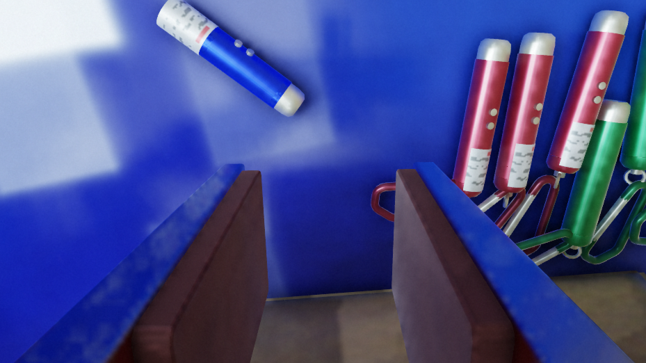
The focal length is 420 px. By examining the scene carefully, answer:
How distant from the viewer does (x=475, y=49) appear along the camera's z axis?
0.564 feet

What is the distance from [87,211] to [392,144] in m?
0.143

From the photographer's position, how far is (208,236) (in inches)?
1.84

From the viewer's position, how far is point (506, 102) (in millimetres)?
179

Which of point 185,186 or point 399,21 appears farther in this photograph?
point 185,186

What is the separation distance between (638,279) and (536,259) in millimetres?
51

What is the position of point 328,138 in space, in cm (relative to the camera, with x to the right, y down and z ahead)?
(0.3, -1.9, 18.5)

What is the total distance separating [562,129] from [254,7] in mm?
136

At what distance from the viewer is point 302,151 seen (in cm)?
18.7

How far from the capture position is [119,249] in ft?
0.670

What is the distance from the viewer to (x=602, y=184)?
175 millimetres

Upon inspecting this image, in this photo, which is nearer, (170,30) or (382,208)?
(170,30)

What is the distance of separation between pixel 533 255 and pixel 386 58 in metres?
0.118

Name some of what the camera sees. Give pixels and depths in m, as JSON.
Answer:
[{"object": "blue pen light", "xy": [229, 55], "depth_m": 0.162}, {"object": "red pen light", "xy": [523, 138], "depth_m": 0.168}]

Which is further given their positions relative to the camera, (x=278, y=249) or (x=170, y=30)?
(x=278, y=249)

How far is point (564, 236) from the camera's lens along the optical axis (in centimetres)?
18.5

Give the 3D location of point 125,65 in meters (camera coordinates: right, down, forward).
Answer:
(-0.082, -0.048, 0.177)

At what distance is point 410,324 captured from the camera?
5.8 cm
